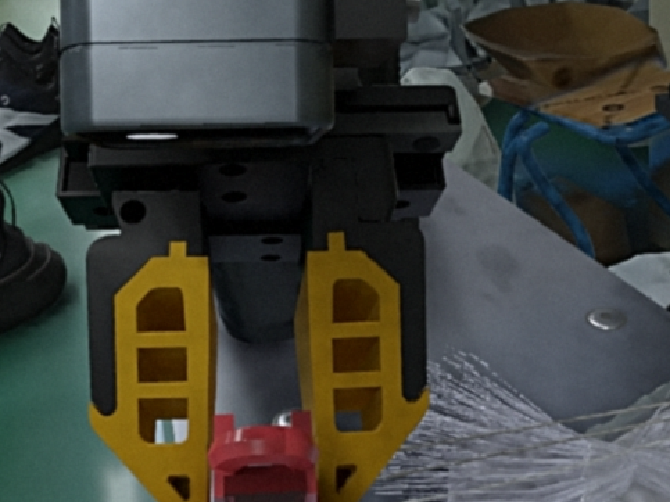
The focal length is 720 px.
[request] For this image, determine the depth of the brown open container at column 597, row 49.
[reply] 141.2 centimetres
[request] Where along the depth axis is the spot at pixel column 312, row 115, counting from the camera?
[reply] 10.4 centimetres
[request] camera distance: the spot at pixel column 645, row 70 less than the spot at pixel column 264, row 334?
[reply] no
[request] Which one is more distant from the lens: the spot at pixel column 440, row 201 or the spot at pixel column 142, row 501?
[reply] the spot at pixel column 440, row 201
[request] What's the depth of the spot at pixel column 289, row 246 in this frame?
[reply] 21.3 centimetres
